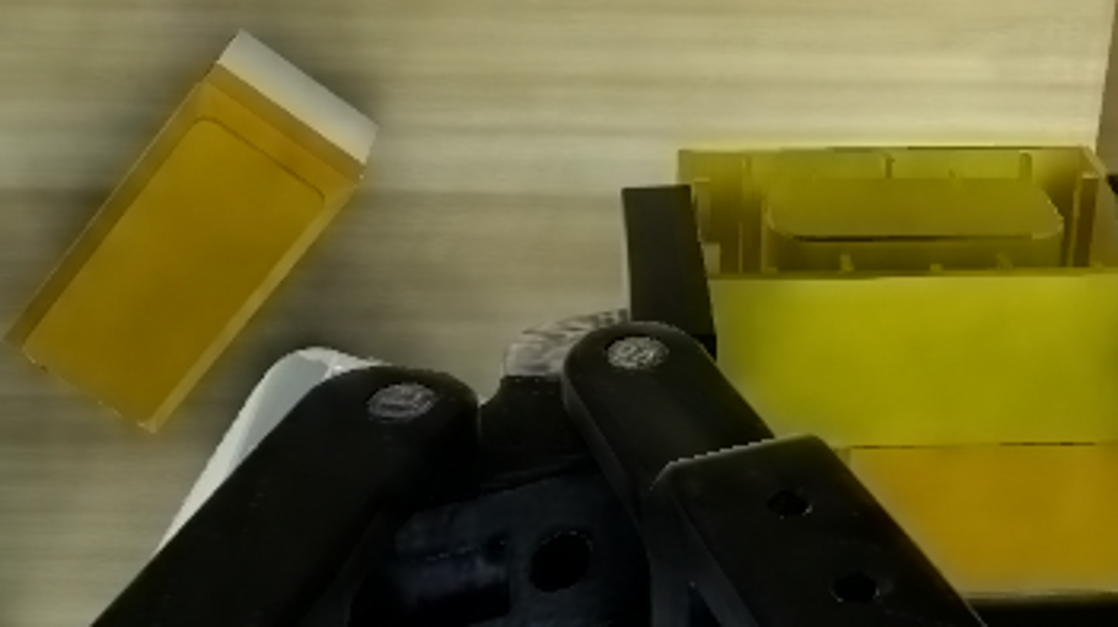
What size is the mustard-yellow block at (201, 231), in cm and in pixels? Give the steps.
Physical size ≈ 6.9 cm
Edges: (79, 390), (317, 83)
Size in the image = √((317 − 79)² + (390 − 83)²) = 388 px
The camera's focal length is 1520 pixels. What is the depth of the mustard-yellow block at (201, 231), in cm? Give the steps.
Depth = focal length × physical size ÷ size in the image = 1520 × 6.9 ÷ 388 = 27.0 cm
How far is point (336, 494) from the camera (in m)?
0.103
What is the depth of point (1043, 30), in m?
0.293
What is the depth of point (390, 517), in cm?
10.5
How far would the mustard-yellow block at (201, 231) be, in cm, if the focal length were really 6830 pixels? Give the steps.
Depth = focal length × physical size ÷ size in the image = 6830 × 6.9 ÷ 388 = 121.5 cm
